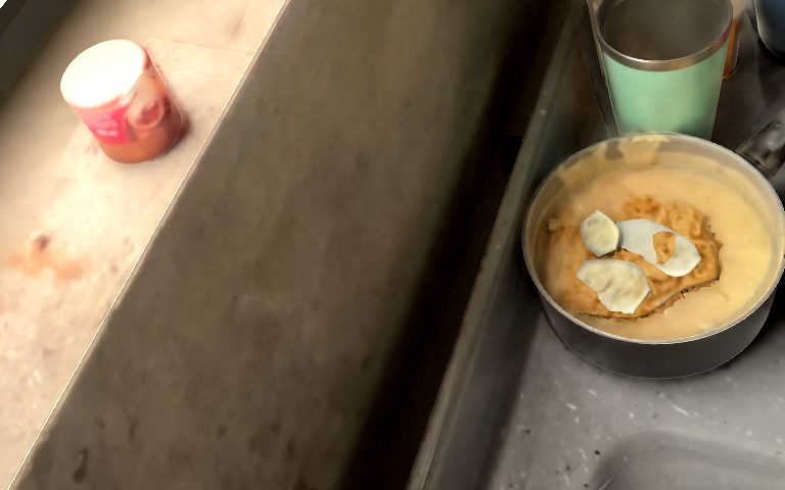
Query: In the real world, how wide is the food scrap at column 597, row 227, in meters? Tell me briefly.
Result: Around 0.024 m, I'd say.
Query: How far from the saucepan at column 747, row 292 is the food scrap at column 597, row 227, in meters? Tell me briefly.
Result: Straight line: 0.108 m.
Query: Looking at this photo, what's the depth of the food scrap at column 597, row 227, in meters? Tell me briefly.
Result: 0.694 m or so.
